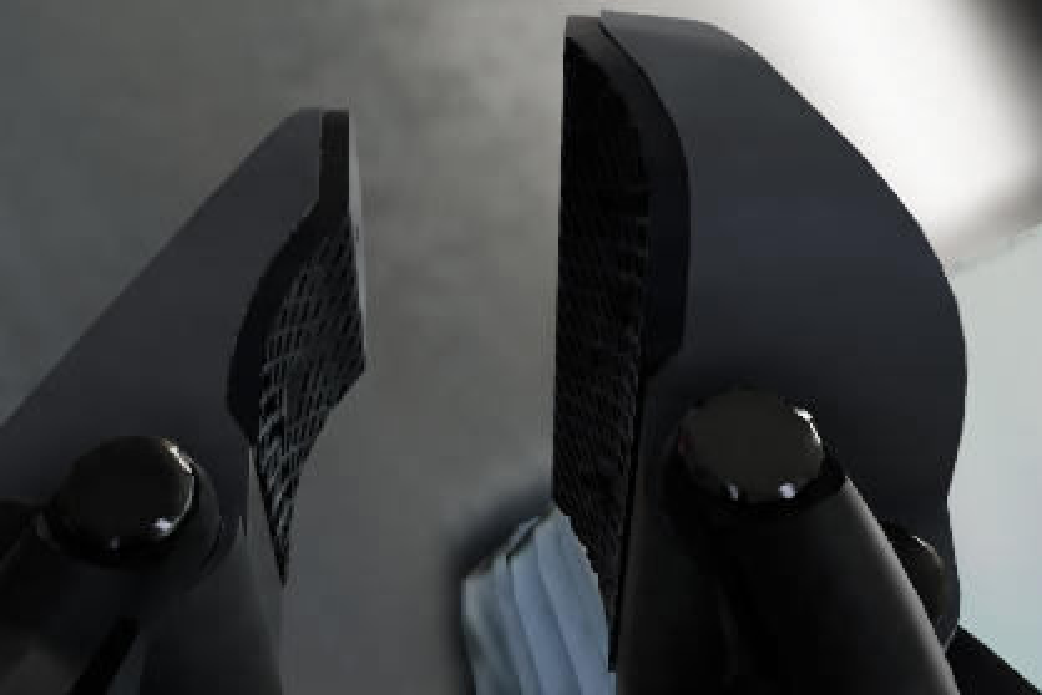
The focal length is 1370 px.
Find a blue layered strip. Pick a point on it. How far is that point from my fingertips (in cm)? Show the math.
Where the fingertips would meet: at (463, 128), depth: about 13.1 cm
Blue layered strip: at (582, 673), depth: about 24.3 cm
Forward = object depth - fingertip depth = 24.3 - 13.1 = 11.2 cm
Right of the fingertips: about 2.1 cm
Down from the fingertips: about 9.1 cm
Distance = sqrt(forward^2 + right^2 + down^2) = sqrt(11.2^2 + 2.1^2 + 9.1^2) = 14.6 cm
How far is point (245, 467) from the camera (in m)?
0.093
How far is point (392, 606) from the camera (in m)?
0.247
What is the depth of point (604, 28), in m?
0.096
